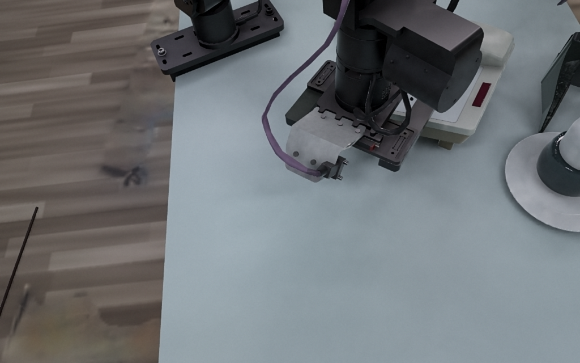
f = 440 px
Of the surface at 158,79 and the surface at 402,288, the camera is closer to the surface at 402,288.
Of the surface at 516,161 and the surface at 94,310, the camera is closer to the surface at 516,161.
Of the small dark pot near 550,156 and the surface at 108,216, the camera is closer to the small dark pot near 550,156.
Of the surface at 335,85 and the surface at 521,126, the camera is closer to the surface at 335,85.
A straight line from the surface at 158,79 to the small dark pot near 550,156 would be 1473 mm long.
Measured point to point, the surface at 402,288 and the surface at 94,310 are 1069 mm apart.
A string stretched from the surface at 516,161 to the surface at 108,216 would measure 1230 mm.
